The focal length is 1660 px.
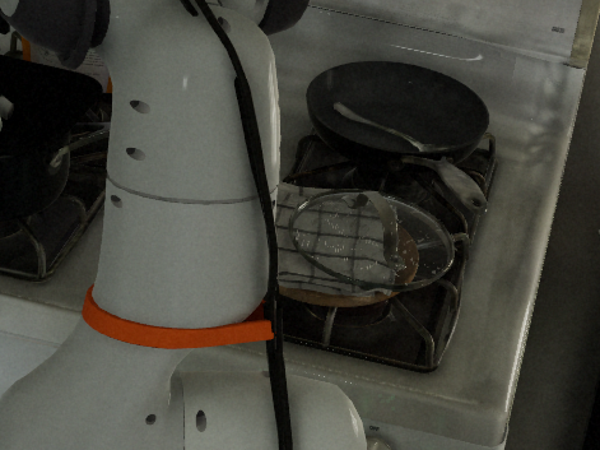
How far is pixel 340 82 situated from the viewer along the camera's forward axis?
6.284 ft

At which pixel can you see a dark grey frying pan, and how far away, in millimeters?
[431, 105], 1927 millimeters

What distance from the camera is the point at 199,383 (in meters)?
1.102

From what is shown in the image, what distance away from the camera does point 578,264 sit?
2331 mm

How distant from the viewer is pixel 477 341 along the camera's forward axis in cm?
163.4

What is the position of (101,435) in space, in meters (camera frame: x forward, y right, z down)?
(1.054, -0.126, 0.133)

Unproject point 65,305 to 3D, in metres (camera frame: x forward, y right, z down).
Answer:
(1.608, -0.226, 0.078)

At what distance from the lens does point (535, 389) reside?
2.460 meters

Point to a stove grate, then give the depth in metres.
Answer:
[465, 247], 1.737 metres

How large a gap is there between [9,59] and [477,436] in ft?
2.075

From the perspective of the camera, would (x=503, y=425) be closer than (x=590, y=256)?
Yes

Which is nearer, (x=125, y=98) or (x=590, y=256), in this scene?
(x=125, y=98)

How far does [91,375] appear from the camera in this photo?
1056mm

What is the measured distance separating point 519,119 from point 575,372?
0.582 metres

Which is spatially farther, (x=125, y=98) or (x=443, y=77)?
(x=443, y=77)

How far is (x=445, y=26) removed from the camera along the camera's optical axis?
6.254 feet

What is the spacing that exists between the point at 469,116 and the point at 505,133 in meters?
0.099

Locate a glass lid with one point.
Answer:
[356, 239]

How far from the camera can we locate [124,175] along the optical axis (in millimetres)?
1027

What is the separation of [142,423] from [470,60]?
1.009 m
